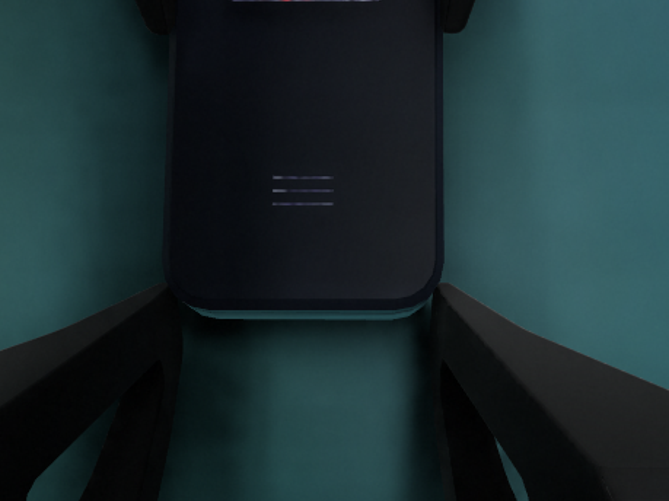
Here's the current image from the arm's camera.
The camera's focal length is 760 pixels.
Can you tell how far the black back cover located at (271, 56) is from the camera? 5.2 inches
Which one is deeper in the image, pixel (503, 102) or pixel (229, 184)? Pixel (503, 102)
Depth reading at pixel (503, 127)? 5.8 inches
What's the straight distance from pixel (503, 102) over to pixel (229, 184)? 2.2 inches
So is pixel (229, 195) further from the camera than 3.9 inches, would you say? Yes
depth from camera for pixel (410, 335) 5.4 inches
